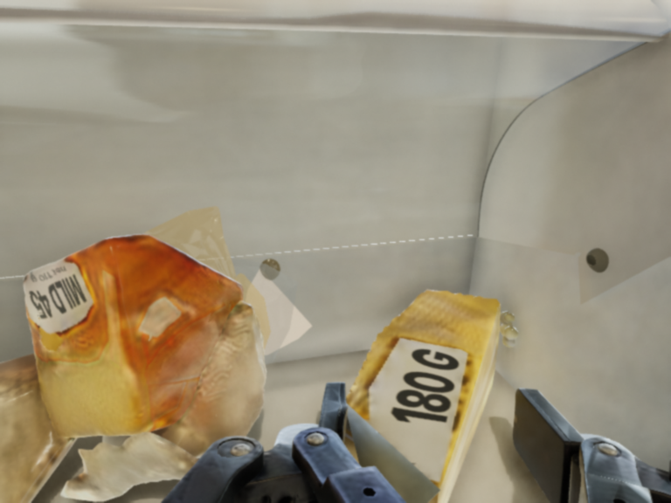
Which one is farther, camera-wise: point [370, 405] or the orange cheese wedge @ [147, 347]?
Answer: point [370, 405]
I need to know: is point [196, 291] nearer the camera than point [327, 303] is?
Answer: yes
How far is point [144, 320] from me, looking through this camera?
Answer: 0.125 metres
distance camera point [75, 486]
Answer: 0.136 metres
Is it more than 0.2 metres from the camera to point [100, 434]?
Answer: no
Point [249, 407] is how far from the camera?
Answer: 0.140 metres
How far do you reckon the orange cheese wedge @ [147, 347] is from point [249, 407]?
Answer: 0.037 metres
